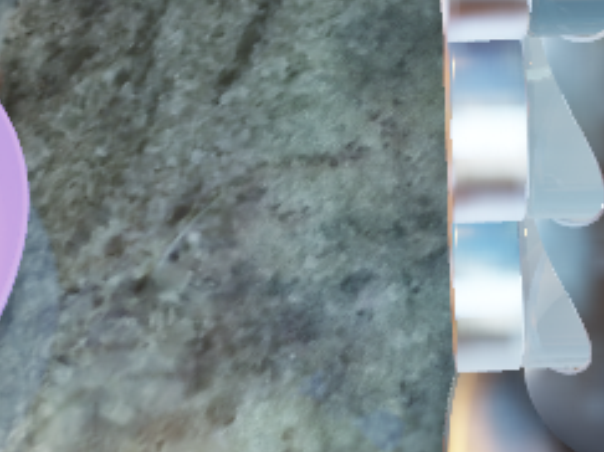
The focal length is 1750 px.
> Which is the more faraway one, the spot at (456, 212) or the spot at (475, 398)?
Comparing the spot at (456, 212) with the spot at (475, 398), the object at greater depth is the spot at (475, 398).
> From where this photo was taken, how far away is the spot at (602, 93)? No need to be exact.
The z-distance from the camera to the spot at (602, 93) is 33 cm.
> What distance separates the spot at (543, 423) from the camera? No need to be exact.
The distance from the camera to the spot at (543, 423) is 44 cm.
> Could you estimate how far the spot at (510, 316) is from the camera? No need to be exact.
The depth at the spot at (510, 316) is 39 cm.
